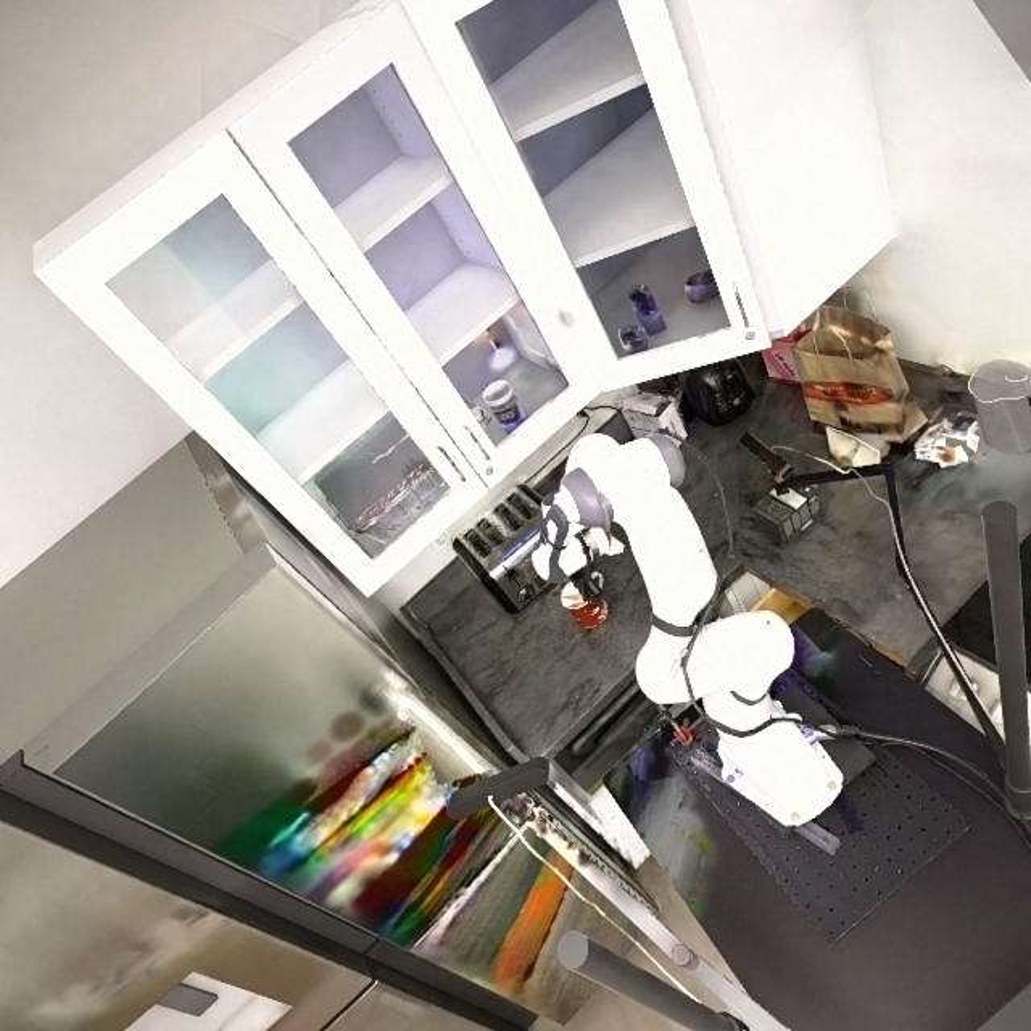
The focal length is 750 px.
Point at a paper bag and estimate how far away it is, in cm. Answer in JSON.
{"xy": [870, 385], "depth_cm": 171.4}
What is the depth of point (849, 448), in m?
1.88
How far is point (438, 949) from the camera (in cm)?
163.3
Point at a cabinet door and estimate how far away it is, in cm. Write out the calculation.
Location: (604, 73)
Edge pixels: (504, 199), (706, 136)
Span in pixels = √((706 − 504)² + (199 − 136)²) = 212 px
True span ≈ 38.5 cm
Depth = focal length × true span / span in pixels = 750 × 38.5 / 212 = 136.2 cm
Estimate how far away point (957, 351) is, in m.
1.73
